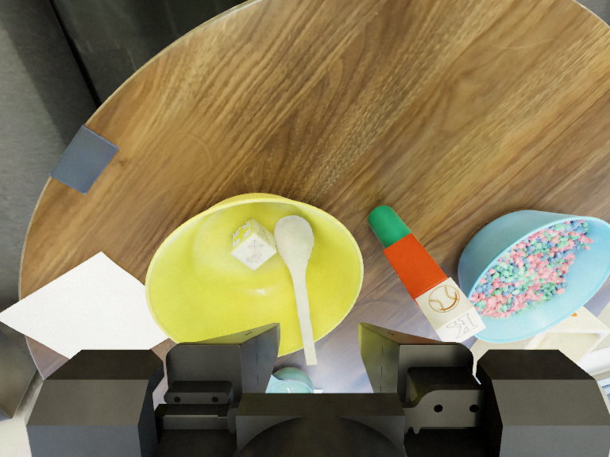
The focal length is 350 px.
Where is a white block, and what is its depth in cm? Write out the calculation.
Location: (247, 244)
Opposite edges: (237, 228), (266, 261)
Apparent size = sqrt((266 - 237)^2 + (261 - 228)^2) = 44 px
Physical size ≈ 4.0 cm
Distance = focal length * physical size / apparent size = 350 * 4.0 / 44 = 31.8 cm
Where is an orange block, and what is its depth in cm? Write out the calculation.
Location: (409, 266)
Opposite edges: (401, 280), (432, 257)
Apparent size = sqrt((432 - 401)^2 + (280 - 257)^2) = 39 px
Physical size ≈ 2.9 cm
Distance = focal length * physical size / apparent size = 350 * 2.9 / 39 = 26.0 cm
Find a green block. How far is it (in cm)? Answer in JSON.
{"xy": [380, 223], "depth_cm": 33.3}
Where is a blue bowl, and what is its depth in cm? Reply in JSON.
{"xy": [481, 252], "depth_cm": 36.1}
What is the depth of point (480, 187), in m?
0.367
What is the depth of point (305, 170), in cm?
31.2
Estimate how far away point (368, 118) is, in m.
0.299
